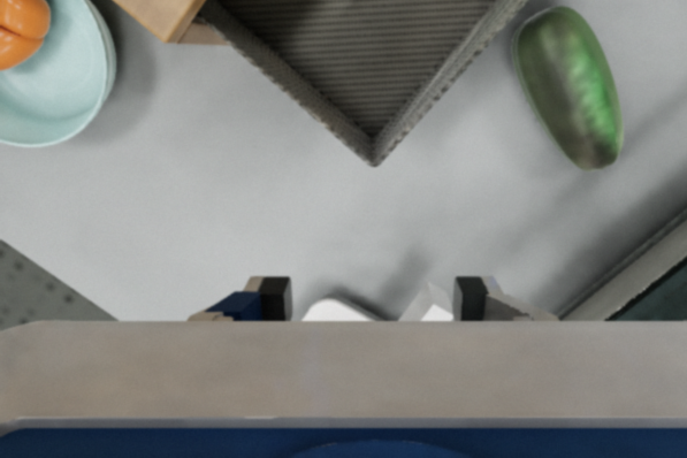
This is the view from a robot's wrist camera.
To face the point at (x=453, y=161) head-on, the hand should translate 6.9 cm right and 0.6 cm up.
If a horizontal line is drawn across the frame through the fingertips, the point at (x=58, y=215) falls above it.
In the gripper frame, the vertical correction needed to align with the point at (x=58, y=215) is 4.1 cm down.
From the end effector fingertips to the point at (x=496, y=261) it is 26.4 cm.
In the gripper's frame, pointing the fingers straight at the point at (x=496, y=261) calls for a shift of 11.3 cm right and 8.5 cm down.
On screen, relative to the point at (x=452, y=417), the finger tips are higher.
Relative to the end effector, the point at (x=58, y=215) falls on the left.
